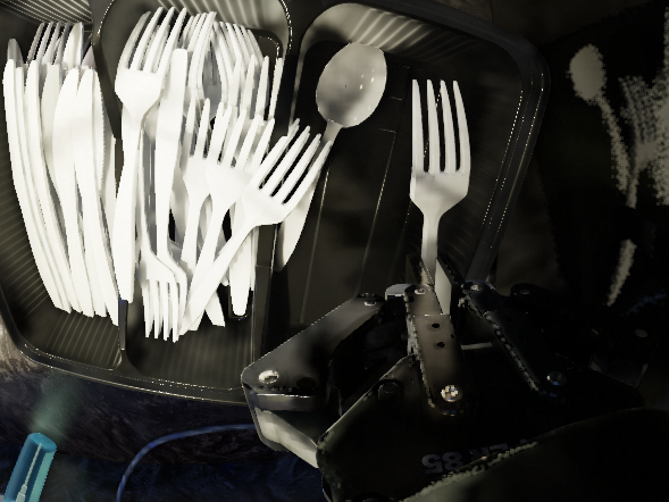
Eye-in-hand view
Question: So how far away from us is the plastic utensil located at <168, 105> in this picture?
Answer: 0.139 m

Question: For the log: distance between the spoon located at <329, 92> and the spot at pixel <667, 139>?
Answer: 0.164 m

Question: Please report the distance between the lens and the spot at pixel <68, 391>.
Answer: 0.291 m

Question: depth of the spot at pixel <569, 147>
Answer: 0.127 m

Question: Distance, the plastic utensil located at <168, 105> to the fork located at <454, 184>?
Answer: 0.133 m

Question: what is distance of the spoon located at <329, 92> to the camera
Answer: 0.178 m

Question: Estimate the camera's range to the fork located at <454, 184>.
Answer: 0.129 m

